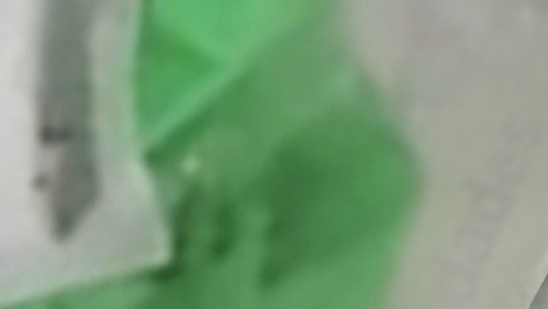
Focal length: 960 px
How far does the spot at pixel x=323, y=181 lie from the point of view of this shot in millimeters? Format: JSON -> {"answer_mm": 117}
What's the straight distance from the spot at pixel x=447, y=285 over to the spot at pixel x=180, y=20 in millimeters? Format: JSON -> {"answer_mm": 50}
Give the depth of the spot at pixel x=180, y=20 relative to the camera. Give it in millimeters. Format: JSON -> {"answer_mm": 128}
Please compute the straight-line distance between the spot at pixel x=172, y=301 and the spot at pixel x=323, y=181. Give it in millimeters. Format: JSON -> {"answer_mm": 24}
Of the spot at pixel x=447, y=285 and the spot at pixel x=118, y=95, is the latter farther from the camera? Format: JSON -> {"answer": true}
